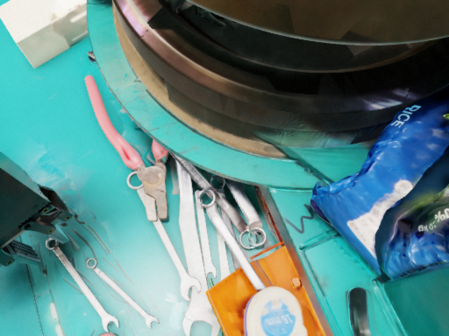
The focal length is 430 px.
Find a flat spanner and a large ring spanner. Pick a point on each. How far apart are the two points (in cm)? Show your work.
Flat spanner: at (208, 268), depth ≈ 51.1 cm
Large ring spanner: at (238, 219), depth ≈ 51.9 cm
Gap in the image plane ≈ 6.8 cm
Depth gap = 51.9 - 51.1 = 0.8 cm
Total distance = sqrt(gap in the image plane^2 + depth gap^2) = sqrt(6.8^2 + 0.8^2) = 6.8 cm
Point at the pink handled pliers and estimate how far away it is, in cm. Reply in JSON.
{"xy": [159, 192], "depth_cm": 52.9}
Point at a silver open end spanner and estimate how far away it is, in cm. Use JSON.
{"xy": [187, 220], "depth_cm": 52.8}
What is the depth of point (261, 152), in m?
0.41
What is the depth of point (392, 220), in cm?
35.3
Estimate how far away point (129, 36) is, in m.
0.40
